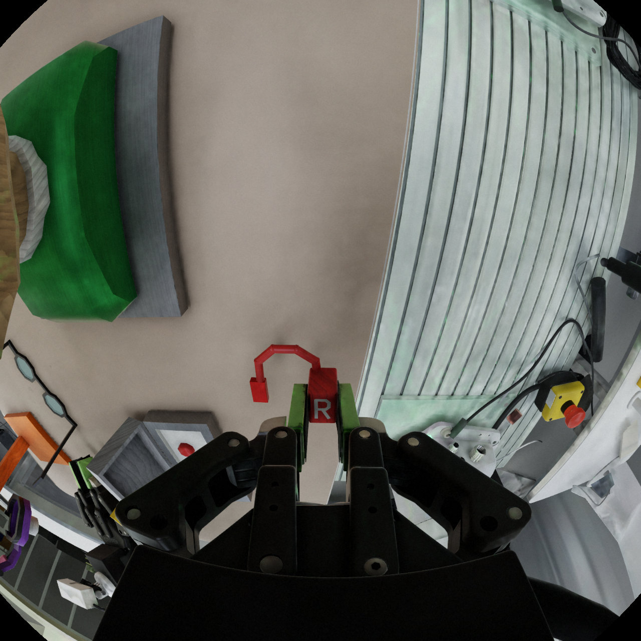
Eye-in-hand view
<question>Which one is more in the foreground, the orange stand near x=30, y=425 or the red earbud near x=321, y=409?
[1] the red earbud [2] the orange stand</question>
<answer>1</answer>
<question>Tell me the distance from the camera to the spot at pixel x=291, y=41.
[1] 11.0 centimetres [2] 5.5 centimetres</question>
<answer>1</answer>
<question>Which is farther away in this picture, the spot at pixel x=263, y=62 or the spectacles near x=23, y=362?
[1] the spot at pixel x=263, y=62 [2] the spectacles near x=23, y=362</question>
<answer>2</answer>
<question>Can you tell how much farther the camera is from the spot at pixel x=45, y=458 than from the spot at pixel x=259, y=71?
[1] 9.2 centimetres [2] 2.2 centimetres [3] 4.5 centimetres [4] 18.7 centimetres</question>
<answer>4</answer>
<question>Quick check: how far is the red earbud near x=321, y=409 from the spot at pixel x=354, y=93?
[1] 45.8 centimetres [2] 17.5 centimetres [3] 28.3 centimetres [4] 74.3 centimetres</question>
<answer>2</answer>
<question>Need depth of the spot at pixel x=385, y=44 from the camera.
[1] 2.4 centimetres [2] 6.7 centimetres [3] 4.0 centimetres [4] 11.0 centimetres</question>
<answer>4</answer>
